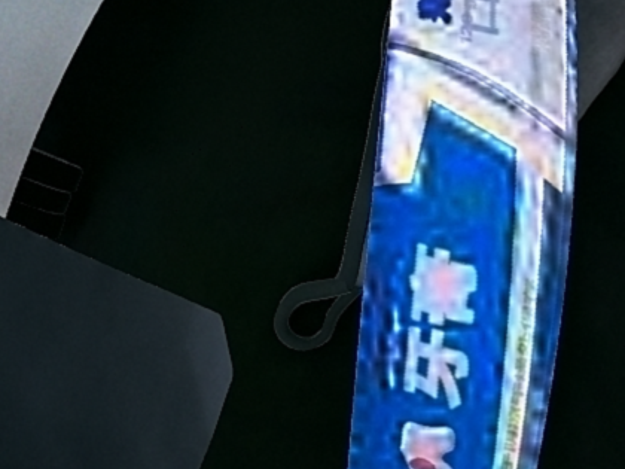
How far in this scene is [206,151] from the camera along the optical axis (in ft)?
0.760

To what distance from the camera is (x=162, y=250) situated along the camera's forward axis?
231 mm

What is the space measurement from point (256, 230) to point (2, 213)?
10.7 cm

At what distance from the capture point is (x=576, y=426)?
0.517 feet

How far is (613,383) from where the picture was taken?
15.5 centimetres

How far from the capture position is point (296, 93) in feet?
0.722

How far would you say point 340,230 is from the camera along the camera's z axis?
0.663 feet

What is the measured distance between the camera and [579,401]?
6.26 inches

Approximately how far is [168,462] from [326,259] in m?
0.150

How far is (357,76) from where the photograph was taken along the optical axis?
8.31 inches

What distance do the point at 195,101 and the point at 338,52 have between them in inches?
2.84

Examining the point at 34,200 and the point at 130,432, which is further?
the point at 34,200

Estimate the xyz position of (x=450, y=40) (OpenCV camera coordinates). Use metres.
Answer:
(0.039, -0.057, 0.140)

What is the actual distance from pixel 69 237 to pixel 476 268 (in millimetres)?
212

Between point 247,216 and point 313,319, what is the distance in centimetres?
5.2

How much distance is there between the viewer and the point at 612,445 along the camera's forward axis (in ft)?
0.497

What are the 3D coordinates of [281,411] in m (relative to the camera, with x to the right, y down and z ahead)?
(-0.013, 0.070, 0.198)

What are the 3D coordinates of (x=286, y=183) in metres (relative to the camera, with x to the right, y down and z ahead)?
(-0.011, -0.021, 0.214)

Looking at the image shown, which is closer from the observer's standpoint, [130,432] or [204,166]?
[130,432]

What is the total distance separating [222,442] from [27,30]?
0.592 ft
